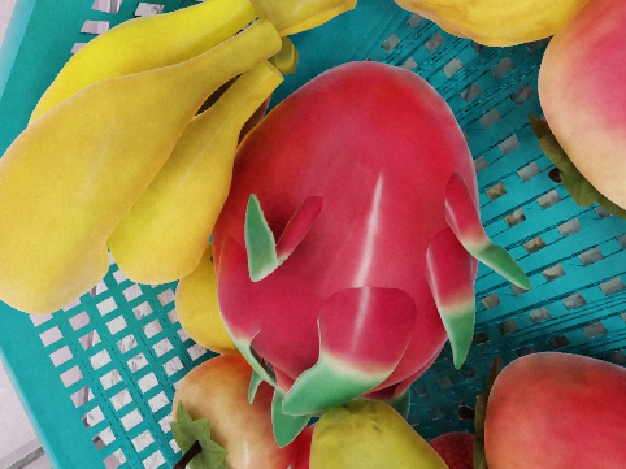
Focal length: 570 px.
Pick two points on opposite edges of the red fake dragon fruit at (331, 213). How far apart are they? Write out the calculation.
True span ≈ 9.7 cm
Edges: (281, 101), (409, 385)
Span in the image = √((409 − 281)² + (385 − 101)²) = 312 px
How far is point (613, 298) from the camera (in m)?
0.181
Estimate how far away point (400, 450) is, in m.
0.155
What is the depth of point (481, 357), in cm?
21.8
